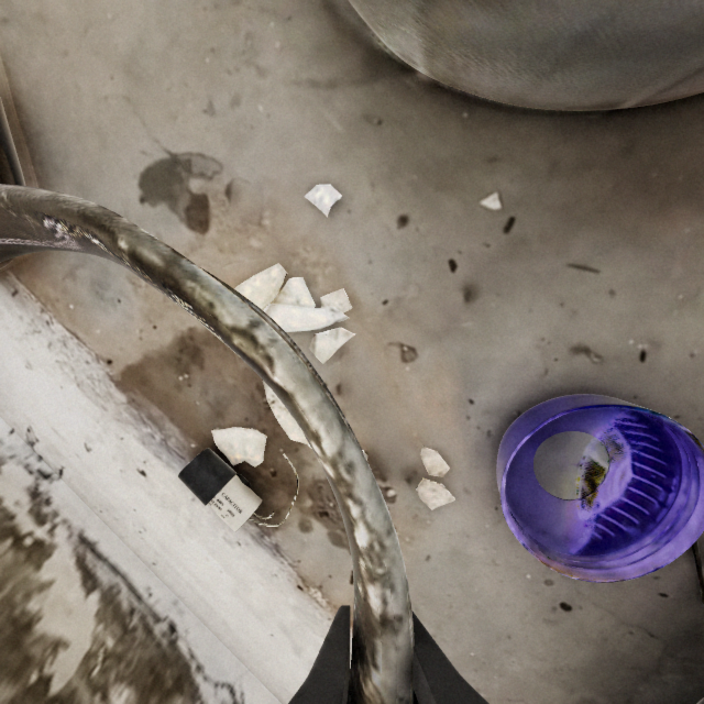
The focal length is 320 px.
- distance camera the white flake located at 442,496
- The distance between the lens and the white flake located at 442,496 is 22 centimeters.
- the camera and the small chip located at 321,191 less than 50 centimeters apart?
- Yep.
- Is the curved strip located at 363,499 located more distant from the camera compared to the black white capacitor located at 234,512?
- Nope.
